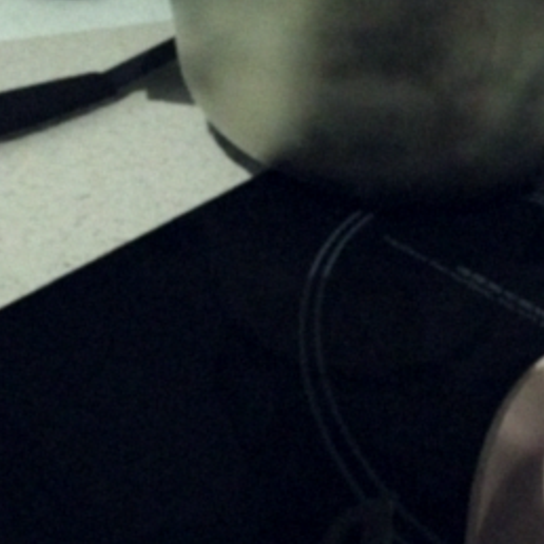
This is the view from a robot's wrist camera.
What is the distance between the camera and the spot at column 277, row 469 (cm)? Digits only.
12.8
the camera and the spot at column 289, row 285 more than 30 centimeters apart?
no
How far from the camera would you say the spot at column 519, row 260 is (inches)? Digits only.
6.6
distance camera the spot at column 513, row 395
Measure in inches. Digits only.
3.2
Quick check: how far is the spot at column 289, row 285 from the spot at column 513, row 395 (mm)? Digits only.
100
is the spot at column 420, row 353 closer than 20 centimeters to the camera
yes
